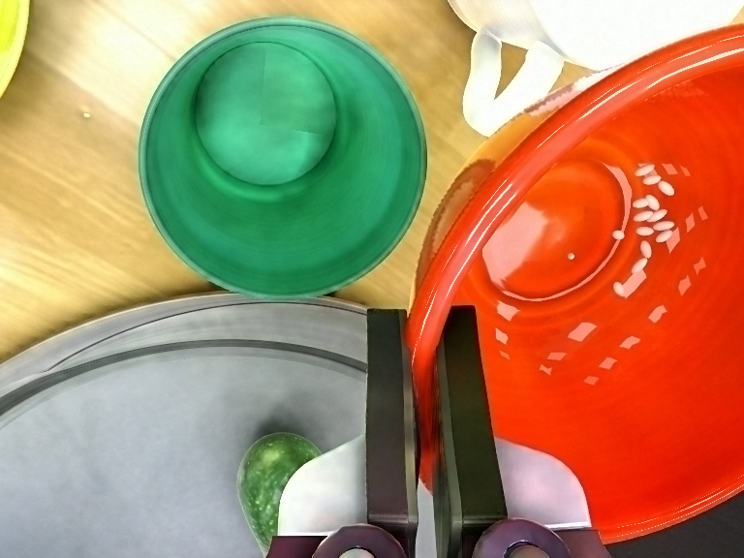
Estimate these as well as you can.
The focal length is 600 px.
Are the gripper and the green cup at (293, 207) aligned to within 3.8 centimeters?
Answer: No
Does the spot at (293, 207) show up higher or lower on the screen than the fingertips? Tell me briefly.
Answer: The spot at (293, 207) is higher in the photo.
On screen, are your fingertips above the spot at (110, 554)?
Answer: Yes.
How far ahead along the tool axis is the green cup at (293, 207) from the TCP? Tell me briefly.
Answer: The axial distance from the jaws to the green cup at (293, 207) is 10.7 centimeters.
